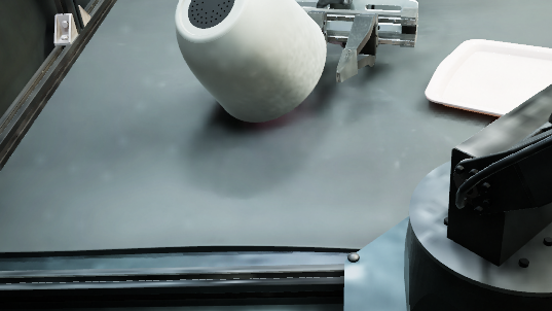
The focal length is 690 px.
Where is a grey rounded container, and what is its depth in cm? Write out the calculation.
Position in the image: (248, 76)
Opposite edges: (185, 61), (324, 61)
Apparent size = 324 - 185 = 139 px
Physical size: about 13.1 cm
Distance from the camera = focal length * physical size / apparent size = 690 * 13.1 / 139 = 65.0 cm
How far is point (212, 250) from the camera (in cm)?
52.4
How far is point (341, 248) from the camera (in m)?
0.512
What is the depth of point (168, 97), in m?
0.725
